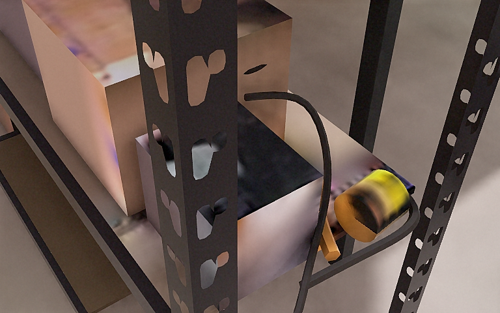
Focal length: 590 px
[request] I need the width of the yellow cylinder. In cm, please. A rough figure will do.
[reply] 5cm
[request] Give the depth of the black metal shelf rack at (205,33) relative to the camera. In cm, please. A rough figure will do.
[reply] 27cm
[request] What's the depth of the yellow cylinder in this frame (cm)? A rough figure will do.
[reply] 53cm
